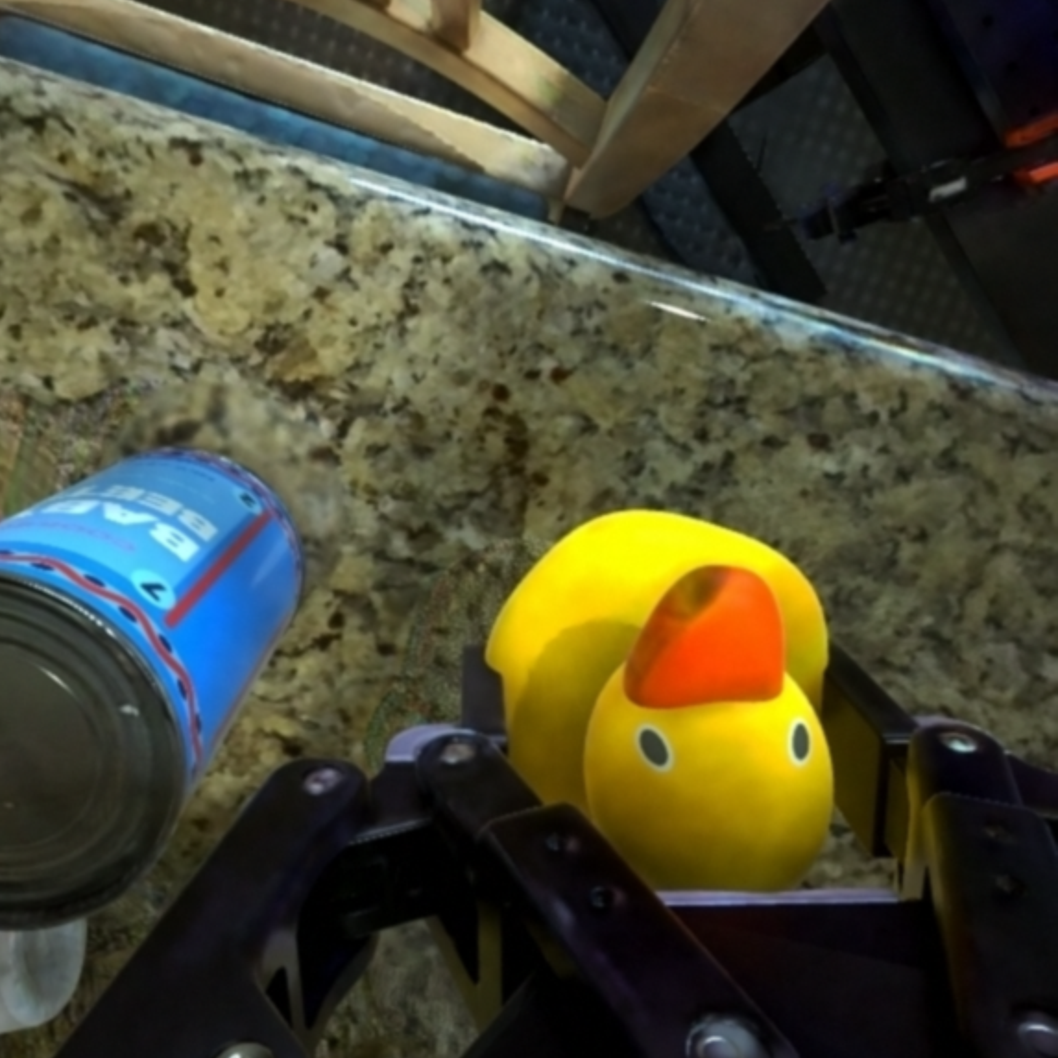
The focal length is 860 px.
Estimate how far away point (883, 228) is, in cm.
114.1
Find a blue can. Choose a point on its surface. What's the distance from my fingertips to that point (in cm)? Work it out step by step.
Where the fingertips would meet: pixel (639, 677), depth ≈ 17.0 cm
Blue can: pixel (37, 767), depth ≈ 16.4 cm
Ahead = object depth - fingertip depth = 16.4 - 17.0 = -0.6 cm
Right of the fingertips ≈ -11.6 cm
Down from the fingertips ≈ 1.6 cm
Straight-line distance = sqrt(ahead^2 + right^2 + down^2) = sqrt((-0.6)^2 + (-11.6)^2 + 1.6^2) = 11.7 cm
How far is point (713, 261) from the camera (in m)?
1.157
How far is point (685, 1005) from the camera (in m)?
0.071
